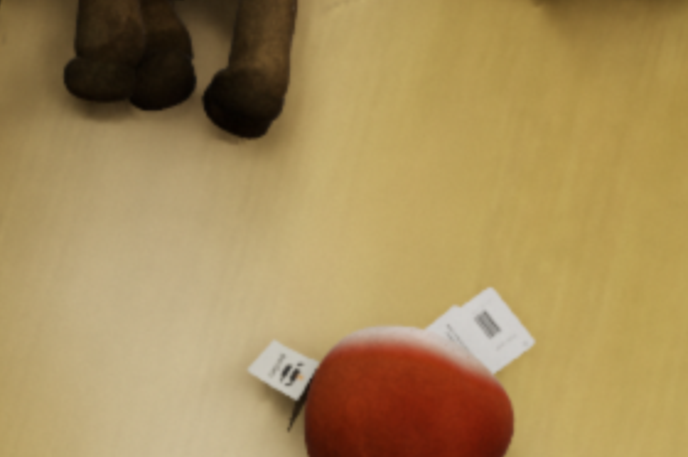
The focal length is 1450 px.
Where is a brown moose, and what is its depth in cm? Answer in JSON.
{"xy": [111, 35], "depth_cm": 61.6}
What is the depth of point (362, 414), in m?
0.560
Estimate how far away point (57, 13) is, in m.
0.668
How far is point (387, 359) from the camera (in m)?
0.564
